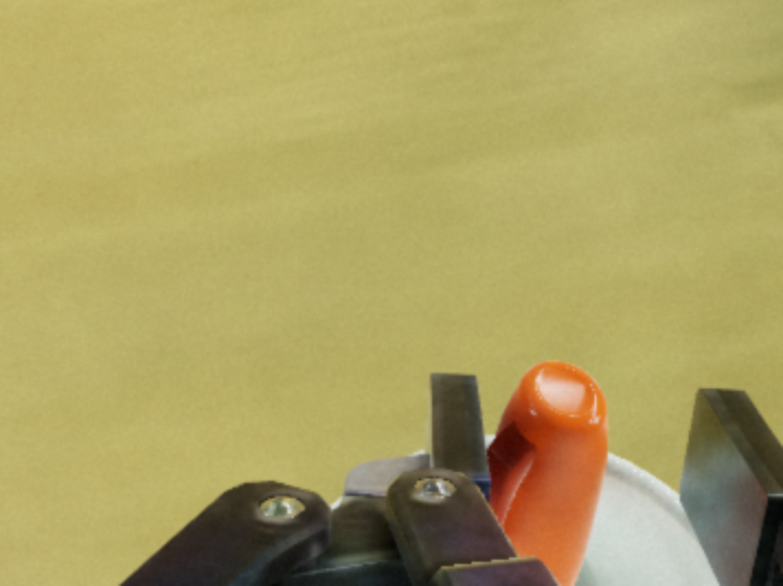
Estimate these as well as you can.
What's the left-right separation from the fingertips to the surface at <466, 354>?
14 mm to the left
What's the distance from my viewpoint to the surface at <466, 354>?
272 mm
